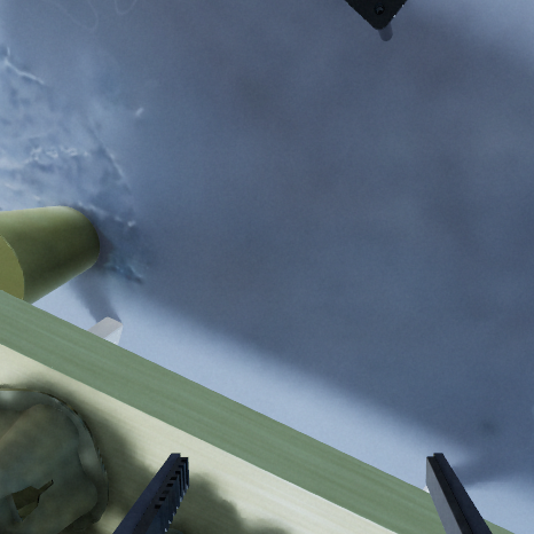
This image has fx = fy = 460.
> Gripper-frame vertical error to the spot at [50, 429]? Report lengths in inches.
The gripper's vertical error to the spot at [50, 429], expressed in its own frame, is 1.2 inches down.
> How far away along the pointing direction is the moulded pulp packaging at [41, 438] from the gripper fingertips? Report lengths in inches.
Around 3.7 inches to go.
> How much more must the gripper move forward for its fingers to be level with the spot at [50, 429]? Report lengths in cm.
About 10.0 centimetres, forward only.
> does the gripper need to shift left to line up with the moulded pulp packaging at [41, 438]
yes
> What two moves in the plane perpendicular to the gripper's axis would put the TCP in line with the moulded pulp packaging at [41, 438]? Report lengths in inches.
Move 6.4 inches to the left and 1.3 inches down.
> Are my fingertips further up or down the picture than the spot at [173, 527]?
The fingertips are further up in the picture.
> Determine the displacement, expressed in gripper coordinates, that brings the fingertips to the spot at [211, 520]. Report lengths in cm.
In gripper coordinates, the offset from the fingertips to the spot at [211, 520] is 6.6 centimetres to the left, 9.9 centimetres down and 11.2 centimetres forward.
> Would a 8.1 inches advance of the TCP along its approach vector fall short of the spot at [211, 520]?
no
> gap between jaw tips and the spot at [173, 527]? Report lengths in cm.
18.7 centimetres.
